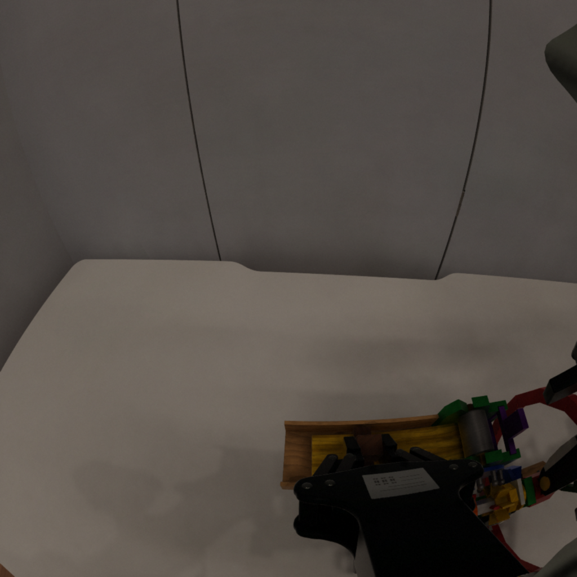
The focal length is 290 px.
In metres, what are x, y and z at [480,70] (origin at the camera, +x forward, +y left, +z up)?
(0.248, -0.249, 0.283)

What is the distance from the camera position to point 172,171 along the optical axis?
1.361 ft

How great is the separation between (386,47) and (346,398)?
1.422 ft

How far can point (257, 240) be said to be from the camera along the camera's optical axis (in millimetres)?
493

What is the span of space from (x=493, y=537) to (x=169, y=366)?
1.271ft

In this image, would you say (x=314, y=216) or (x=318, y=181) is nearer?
(x=318, y=181)

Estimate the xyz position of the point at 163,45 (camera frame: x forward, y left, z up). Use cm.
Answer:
(27.6, 16.9, 32.9)

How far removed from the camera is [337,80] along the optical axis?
30.1cm

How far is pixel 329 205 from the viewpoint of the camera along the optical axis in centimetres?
43.1

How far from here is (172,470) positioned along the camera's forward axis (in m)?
0.265

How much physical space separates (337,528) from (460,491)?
62 mm

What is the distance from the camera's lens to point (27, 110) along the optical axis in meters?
0.320

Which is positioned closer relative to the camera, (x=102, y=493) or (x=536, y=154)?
(x=102, y=493)

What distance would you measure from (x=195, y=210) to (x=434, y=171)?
381 mm

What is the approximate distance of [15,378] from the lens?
13.06 inches

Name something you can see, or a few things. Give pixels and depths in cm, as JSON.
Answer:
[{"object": "blue pegged disc", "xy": [498, 470], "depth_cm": 14.5}, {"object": "roller", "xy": [475, 436], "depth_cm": 15.1}]

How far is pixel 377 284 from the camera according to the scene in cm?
46.5

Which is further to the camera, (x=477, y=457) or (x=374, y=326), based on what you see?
(x=374, y=326)
